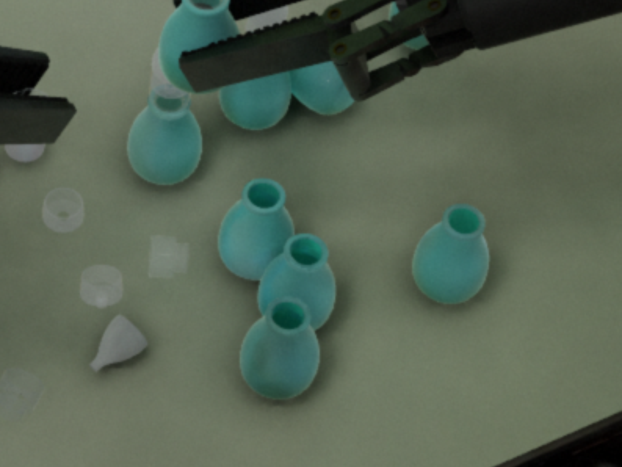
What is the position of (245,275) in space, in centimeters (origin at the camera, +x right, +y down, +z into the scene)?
(-3.2, 2.0, 96.3)

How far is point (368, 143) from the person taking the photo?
103.2 centimetres

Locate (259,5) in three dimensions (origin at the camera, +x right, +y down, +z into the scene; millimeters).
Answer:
(-23, -101, 886)

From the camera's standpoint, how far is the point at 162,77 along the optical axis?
939mm

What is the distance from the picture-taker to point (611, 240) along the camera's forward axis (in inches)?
39.93

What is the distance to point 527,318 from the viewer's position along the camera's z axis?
0.981 metres

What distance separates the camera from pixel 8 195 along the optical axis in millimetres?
987

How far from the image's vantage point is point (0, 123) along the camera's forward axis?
2.627ft

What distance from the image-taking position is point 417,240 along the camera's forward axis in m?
1.000

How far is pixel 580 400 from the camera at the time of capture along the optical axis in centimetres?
95.7
